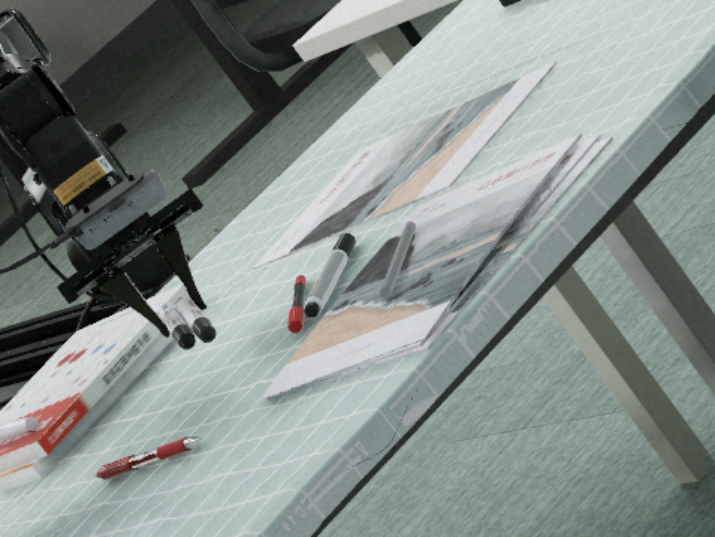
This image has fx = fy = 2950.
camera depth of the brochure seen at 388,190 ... 2.72 meters
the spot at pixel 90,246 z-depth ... 2.50 meters
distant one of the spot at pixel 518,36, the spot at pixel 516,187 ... the spot at pixel 518,36
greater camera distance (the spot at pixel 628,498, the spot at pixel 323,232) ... the spot at pixel 628,498
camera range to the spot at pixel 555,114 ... 2.58 meters
